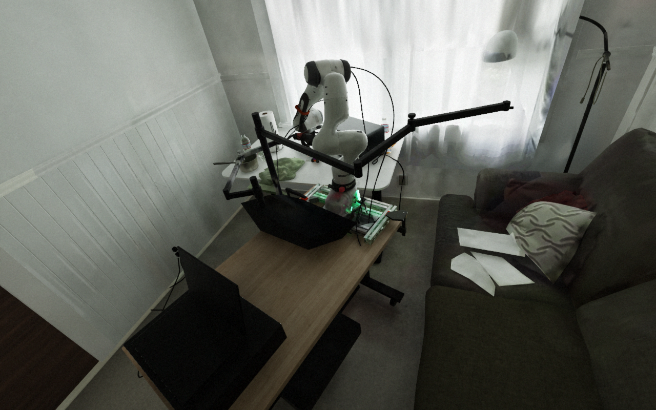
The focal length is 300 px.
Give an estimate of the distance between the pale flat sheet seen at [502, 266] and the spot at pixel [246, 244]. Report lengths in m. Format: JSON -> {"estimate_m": 1.32}
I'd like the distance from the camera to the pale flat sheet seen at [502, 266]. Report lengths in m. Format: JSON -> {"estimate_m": 1.54}
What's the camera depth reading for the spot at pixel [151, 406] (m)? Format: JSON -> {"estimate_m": 1.65}
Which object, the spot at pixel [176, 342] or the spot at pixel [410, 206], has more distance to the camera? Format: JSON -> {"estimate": "spot at pixel [410, 206]"}
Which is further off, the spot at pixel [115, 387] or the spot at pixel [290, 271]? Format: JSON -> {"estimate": "spot at pixel [115, 387]"}
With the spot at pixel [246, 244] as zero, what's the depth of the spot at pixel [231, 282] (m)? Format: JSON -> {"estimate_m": -0.59}
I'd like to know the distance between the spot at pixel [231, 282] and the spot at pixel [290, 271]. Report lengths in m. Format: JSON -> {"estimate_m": 0.44}
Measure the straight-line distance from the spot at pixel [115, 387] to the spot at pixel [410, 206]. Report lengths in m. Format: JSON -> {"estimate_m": 2.47}
